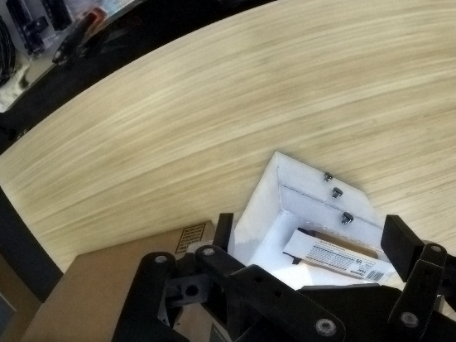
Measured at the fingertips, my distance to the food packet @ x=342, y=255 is 14 centimetres.
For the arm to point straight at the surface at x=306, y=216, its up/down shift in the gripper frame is 5 centimetres down.
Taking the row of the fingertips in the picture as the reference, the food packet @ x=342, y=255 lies below it.
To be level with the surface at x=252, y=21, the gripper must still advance 24 centimetres.
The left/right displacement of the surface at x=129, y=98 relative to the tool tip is 22 centimetres to the left.
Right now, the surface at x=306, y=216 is 12 centimetres from the gripper tips.
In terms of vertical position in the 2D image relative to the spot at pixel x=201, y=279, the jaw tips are further up.
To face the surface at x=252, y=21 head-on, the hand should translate 4 centimetres to the left and 16 centimetres up.
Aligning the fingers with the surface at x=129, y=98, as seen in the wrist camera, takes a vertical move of 7 centimetres up.
